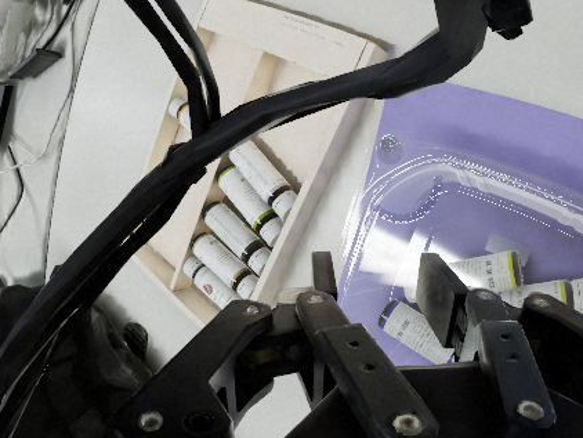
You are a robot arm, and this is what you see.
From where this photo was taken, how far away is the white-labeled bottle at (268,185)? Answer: Approximately 33.3 cm
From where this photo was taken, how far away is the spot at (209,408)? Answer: Approximately 7.8 cm
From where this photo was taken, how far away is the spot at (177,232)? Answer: Approximately 43.0 cm
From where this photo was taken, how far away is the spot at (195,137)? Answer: Approximately 7.4 cm
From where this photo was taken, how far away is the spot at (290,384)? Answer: Approximately 36.6 cm
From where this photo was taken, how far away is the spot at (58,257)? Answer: Approximately 59.3 cm
